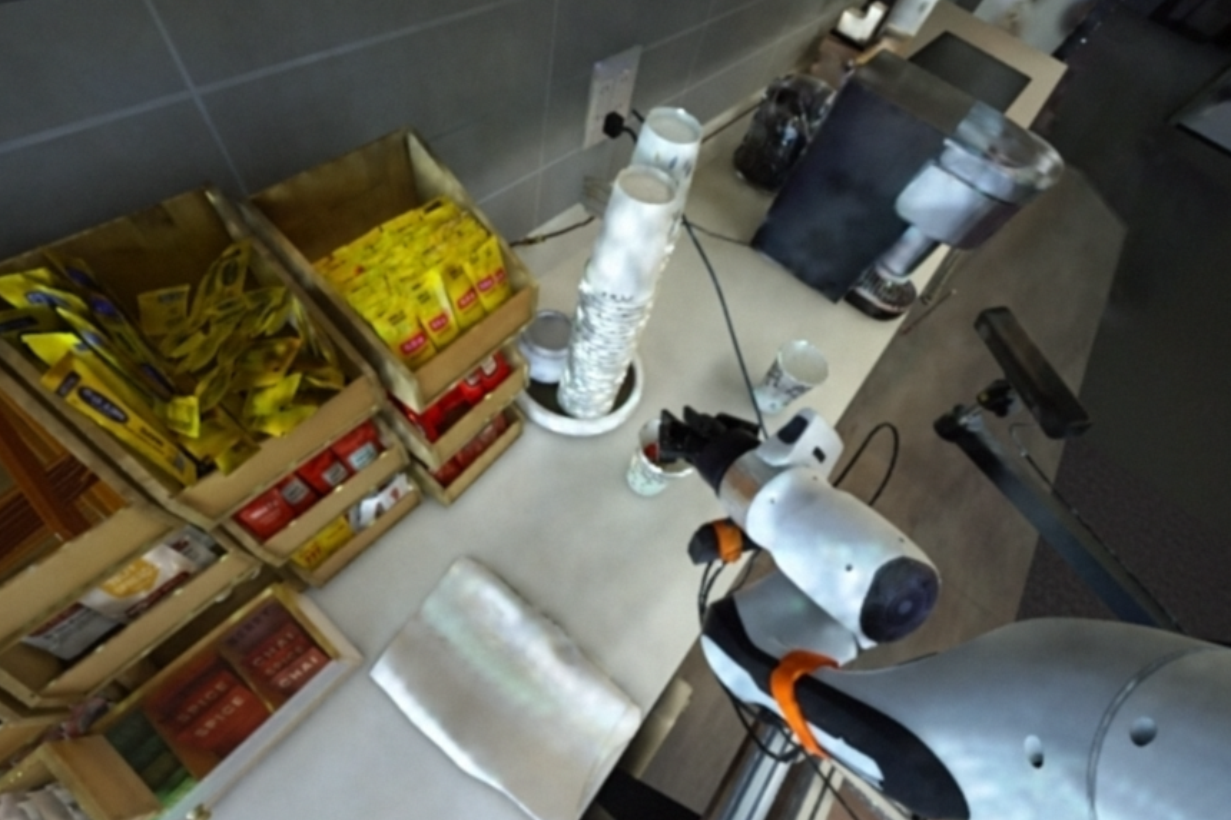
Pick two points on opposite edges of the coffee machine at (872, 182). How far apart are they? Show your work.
Physical span ≈ 35.2 cm
Edges: (805, 143), (981, 245)
Apparent span = √((981 − 805)² + (245 − 143)²) = 203 px
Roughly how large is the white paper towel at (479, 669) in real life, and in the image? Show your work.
Physical span ≈ 28.8 cm
Edges: (415, 614), (596, 770)
Apparent span = √((596 − 415)² + (770 − 614)²) = 239 px
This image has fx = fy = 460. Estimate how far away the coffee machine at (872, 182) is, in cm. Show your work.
Distance from the camera = focal length × physical span / apparent span = 460 × 35.2 / 203 = 79.8 cm
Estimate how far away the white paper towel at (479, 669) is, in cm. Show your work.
Distance from the camera = focal length × physical span / apparent span = 460 × 28.8 / 239 = 55.4 cm
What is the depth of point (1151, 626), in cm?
51.1
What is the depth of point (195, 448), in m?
0.311
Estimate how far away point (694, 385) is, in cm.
83.5
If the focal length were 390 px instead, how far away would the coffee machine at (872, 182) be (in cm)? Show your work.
Distance from the camera = focal length × physical span / apparent span = 390 × 35.2 / 203 = 67.6 cm
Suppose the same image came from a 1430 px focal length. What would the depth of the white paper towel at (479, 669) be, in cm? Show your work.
Distance from the camera = focal length × physical span / apparent span = 1430 × 28.8 / 239 = 172.3 cm
